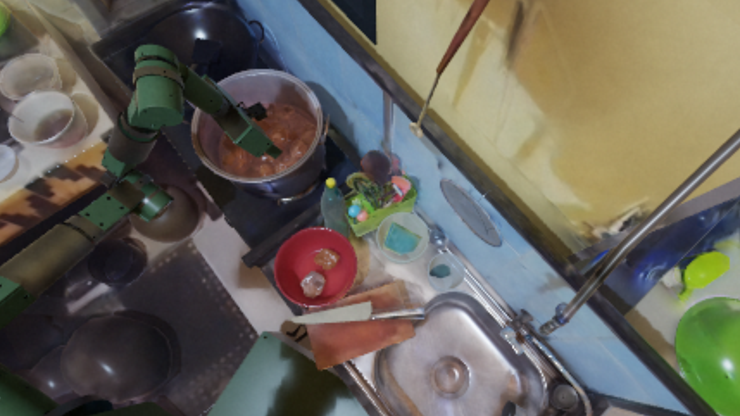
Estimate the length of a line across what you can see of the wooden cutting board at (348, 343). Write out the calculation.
Actual span ~ 21.7 cm
Edges: (310, 346), (403, 340)
Apparent span = sqrt((403 - 310)**2 + (346 - 340)**2) = 93 px
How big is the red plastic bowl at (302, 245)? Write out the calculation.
Actual span ~ 19.8 cm
Edges: (274, 266), (357, 266)
Apparent span = 357 - 274 = 83 px
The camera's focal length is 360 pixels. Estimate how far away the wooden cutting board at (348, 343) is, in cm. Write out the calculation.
Distance = focal length * actual span / apparent span = 360 * 21.7 / 93 = 84.0 cm
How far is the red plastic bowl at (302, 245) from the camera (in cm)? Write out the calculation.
Distance = focal length * actual span / apparent span = 360 * 19.8 / 83 = 85.9 cm
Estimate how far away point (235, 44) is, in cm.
107.8
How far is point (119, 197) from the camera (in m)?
0.692
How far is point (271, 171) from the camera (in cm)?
91.6
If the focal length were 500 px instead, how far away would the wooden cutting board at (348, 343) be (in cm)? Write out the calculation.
Distance = focal length * actual span / apparent span = 500 * 21.7 / 93 = 116.7 cm
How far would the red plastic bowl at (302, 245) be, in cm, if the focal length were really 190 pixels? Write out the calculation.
Distance = focal length * actual span / apparent span = 190 * 19.8 / 83 = 45.3 cm
